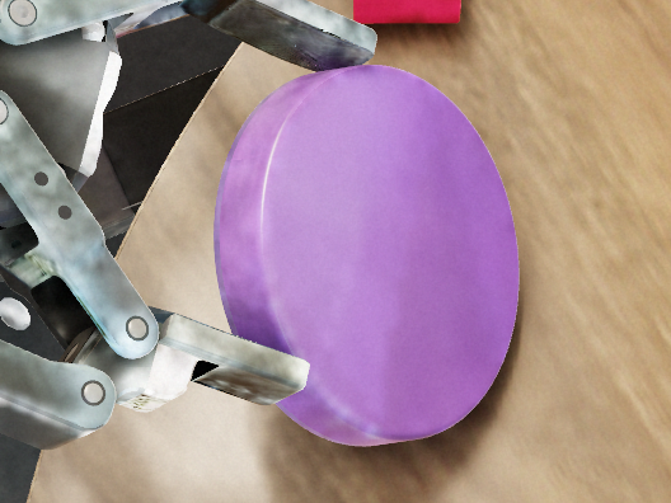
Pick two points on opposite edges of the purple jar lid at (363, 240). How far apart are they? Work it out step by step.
Actual size ≈ 9.1 cm
Edge pixels: (335, 68), (397, 441)
Apparent size = √((397 - 335)² + (441 - 68)²) = 378 px
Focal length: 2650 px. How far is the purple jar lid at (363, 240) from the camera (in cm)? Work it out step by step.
Distance = focal length · actual size / apparent size = 2650 · 9.1 / 378 = 63.8 cm
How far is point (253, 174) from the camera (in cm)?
61.9
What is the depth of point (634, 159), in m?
0.707
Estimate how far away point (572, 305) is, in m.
0.692
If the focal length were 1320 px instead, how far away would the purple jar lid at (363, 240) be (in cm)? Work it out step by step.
Distance = focal length · actual size / apparent size = 1320 · 9.1 / 378 = 31.8 cm
